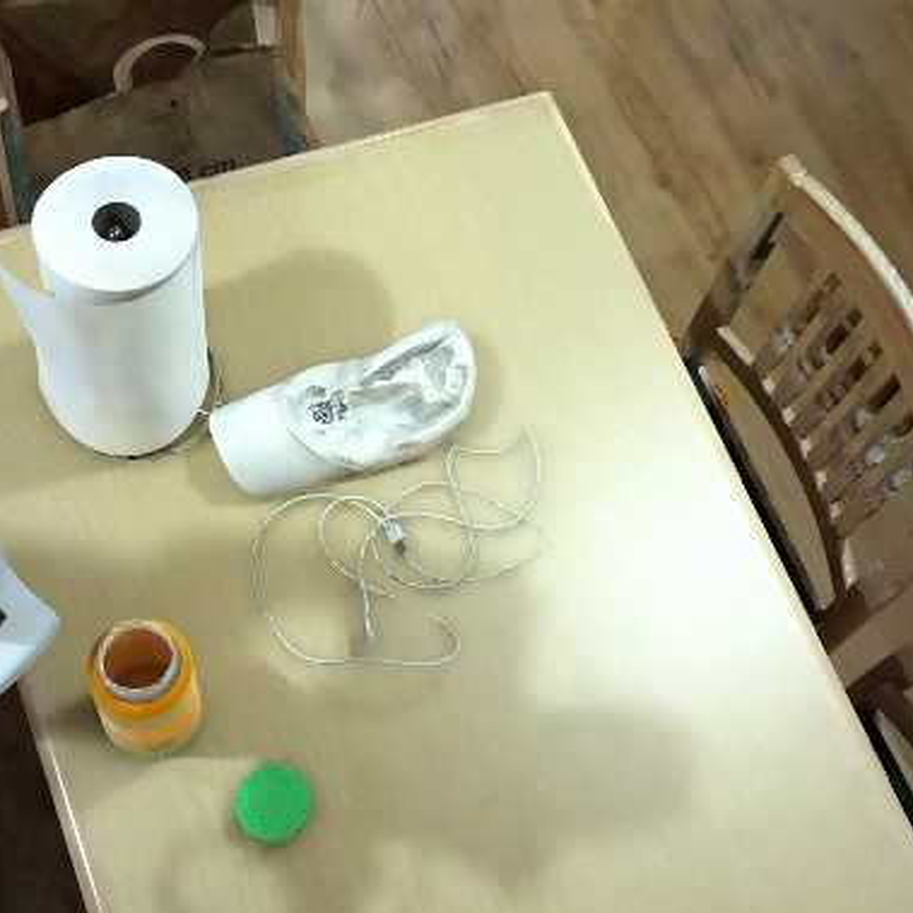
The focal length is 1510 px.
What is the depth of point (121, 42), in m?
1.754
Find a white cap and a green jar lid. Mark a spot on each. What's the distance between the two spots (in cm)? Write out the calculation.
White cap: pixel (355, 425), depth ≈ 153.4 cm
Green jar lid: pixel (285, 813), depth ≈ 139.4 cm
Gap in the image plane ≈ 36.4 cm
Depth gap = 153.4 - 139.4 = 14.0 cm
Total distance = sqrt(gap in the image plane^2 + depth gap^2) = sqrt(36.4^2 + 14.0^2) = 39.0 cm
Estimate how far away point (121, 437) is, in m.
1.479
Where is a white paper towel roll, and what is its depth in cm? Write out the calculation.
Position in the image: (126, 340)
Edge pixels: (35, 344), (202, 282)
Apparent size = sqrt((202 - 35)^2 + (344 - 282)^2) = 178 px
Actual size ≈ 16.5 cm
Depth = focal length * actual size / apparent size = 1510 * 16.5 / 178 = 140.0 cm
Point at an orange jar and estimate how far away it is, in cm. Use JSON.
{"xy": [143, 675], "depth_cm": 144.0}
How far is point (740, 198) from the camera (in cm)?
270.4
